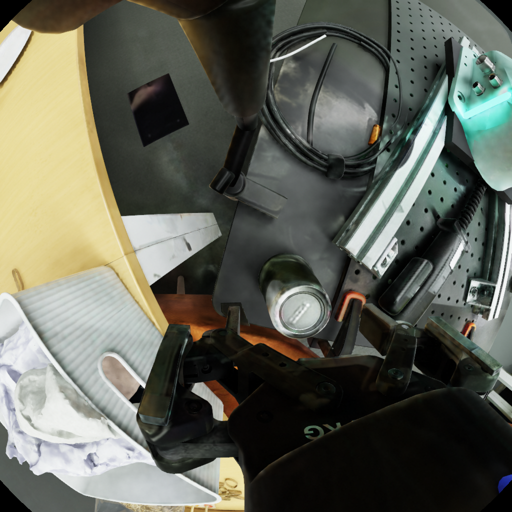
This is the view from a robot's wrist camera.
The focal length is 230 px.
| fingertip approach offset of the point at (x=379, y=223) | 62 millimeters |
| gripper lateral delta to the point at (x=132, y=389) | left: 206 millimeters |
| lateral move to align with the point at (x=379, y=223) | right: 95 millimeters |
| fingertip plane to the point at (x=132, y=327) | 59 millimeters |
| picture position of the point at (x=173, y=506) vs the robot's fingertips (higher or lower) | lower |
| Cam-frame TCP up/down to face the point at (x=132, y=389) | down |
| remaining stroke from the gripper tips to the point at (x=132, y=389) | 70 millimeters |
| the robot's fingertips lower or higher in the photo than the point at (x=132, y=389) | higher |
